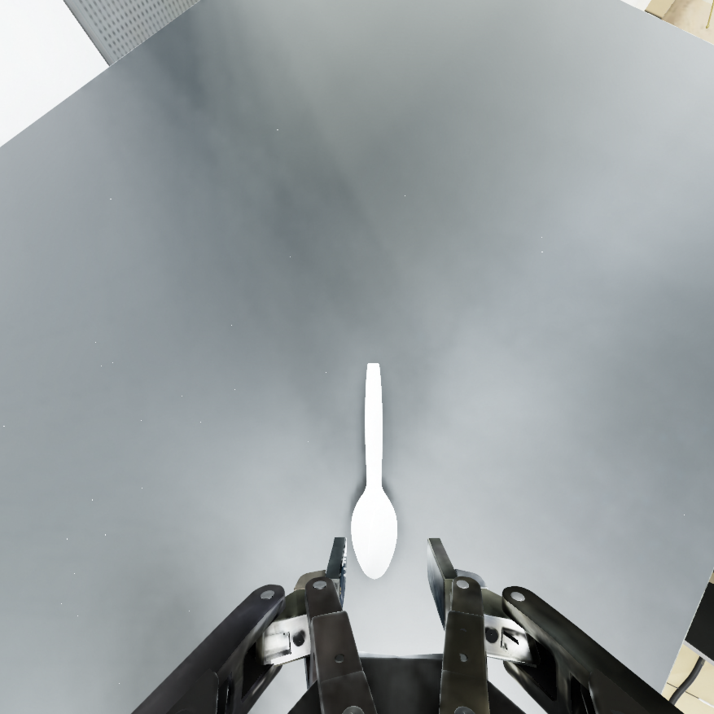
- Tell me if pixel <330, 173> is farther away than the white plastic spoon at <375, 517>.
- yes
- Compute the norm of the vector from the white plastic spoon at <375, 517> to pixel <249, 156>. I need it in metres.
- Roughly 0.340 m.
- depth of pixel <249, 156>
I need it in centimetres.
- I'd estimate 29.7 cm.
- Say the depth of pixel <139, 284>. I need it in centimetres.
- Maybe 26.5 cm.
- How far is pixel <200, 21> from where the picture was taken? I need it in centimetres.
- Approximately 34.7 cm.
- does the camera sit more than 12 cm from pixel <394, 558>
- yes
